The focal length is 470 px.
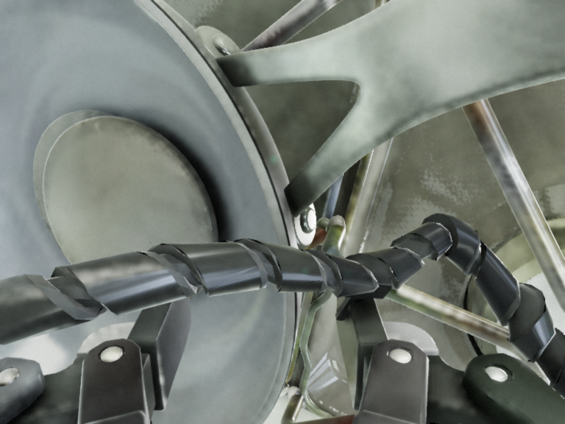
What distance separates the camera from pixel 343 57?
0.088m

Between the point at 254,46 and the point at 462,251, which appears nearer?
the point at 462,251

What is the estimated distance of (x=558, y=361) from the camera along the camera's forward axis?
109 mm

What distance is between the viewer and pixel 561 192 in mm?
180

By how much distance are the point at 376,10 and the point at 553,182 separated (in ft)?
0.453

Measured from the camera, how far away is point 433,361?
0.345 feet

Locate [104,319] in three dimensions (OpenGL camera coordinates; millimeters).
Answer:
(-94, -56, -246)

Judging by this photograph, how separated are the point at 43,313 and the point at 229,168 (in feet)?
0.397

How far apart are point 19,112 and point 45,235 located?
0.064 meters

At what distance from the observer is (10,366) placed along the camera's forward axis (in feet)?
0.314

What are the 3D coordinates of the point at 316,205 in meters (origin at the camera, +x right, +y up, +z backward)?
(0.017, 0.004, -0.235)

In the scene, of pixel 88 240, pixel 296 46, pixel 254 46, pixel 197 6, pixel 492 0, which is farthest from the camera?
pixel 197 6

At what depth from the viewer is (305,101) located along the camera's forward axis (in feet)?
0.716

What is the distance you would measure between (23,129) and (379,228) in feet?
0.582

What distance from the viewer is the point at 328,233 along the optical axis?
0.641 ft

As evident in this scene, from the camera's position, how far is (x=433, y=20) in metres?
0.074

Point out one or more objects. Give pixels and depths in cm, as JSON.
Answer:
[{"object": "grate", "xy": [483, 111], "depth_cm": 13.4}]

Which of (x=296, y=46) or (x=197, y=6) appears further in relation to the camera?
(x=197, y=6)
